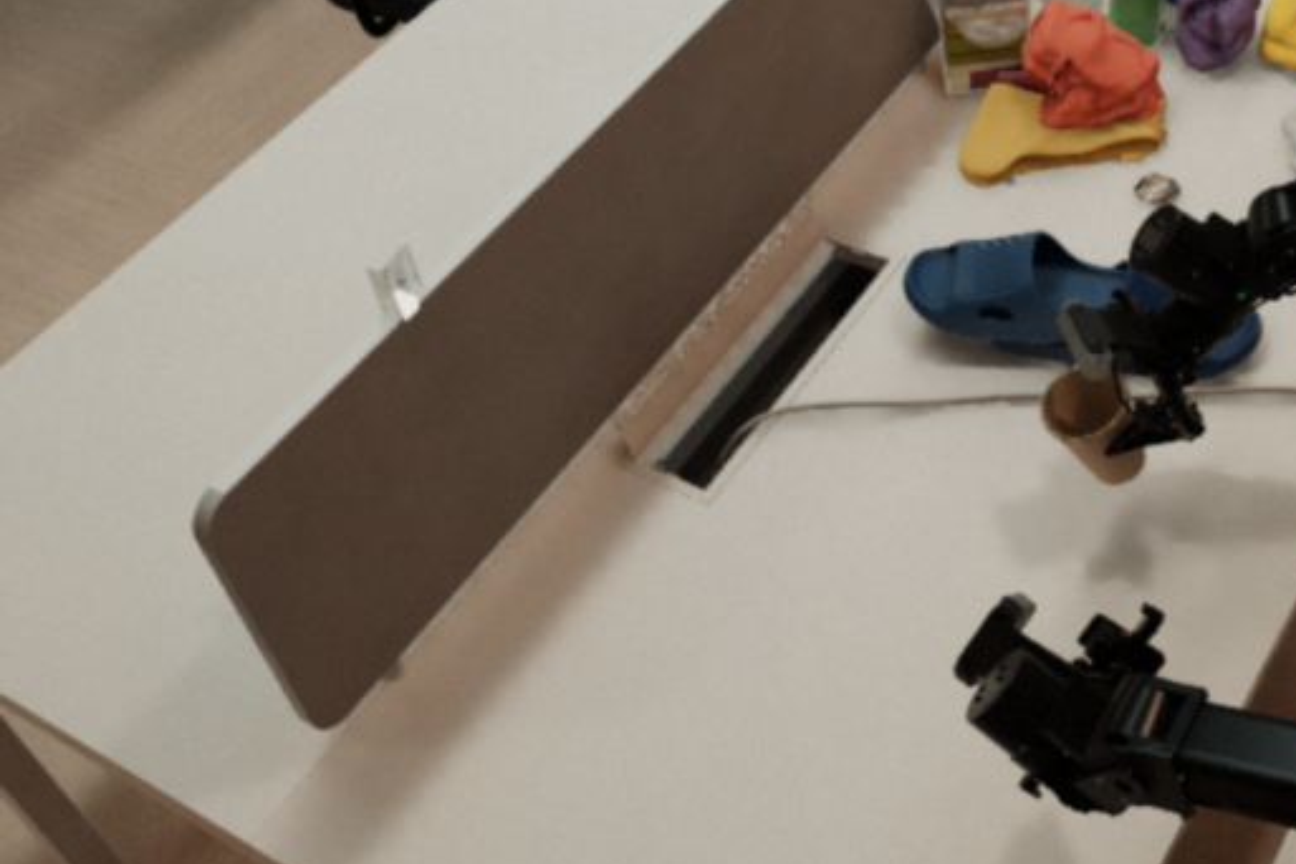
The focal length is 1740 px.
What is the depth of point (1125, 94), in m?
1.996
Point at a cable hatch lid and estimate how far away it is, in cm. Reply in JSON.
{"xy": [761, 289], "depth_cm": 190.0}
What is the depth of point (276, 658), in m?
1.461
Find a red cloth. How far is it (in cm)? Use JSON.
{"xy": [1067, 36], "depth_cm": 197.9}
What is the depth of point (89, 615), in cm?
172.0
